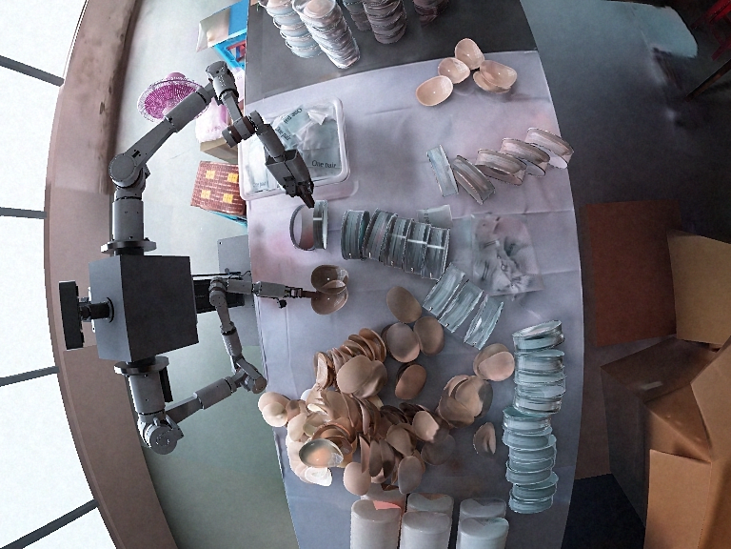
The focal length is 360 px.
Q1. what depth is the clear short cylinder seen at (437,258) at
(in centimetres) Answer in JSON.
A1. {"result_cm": 102.3}

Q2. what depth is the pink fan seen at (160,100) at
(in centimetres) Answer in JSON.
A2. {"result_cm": 128.0}

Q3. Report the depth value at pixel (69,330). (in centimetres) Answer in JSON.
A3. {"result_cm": 59.3}

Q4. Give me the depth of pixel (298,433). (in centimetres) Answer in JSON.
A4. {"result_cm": 115.8}

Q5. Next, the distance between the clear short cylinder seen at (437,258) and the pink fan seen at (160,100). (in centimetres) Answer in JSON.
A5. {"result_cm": 136.0}

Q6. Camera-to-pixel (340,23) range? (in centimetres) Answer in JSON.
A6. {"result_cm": 95.1}

